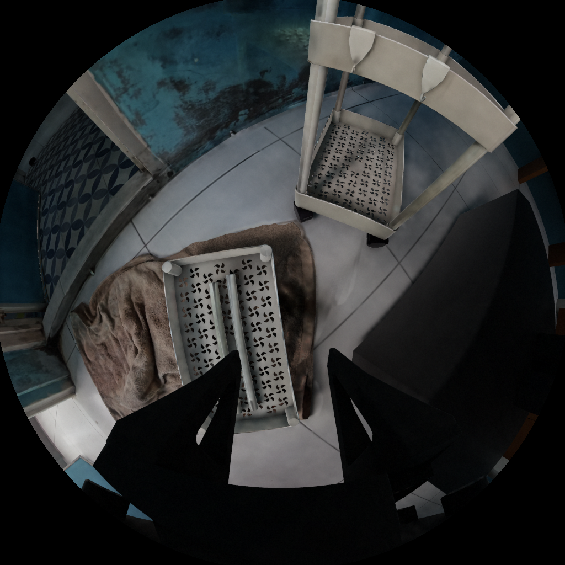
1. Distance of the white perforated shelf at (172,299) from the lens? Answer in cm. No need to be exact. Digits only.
31
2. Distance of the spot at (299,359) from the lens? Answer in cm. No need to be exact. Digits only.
34
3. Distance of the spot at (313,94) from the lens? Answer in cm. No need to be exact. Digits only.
12
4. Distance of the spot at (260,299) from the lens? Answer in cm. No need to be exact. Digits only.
34
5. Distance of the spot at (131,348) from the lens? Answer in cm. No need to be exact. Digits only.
32
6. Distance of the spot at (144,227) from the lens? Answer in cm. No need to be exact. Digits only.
36
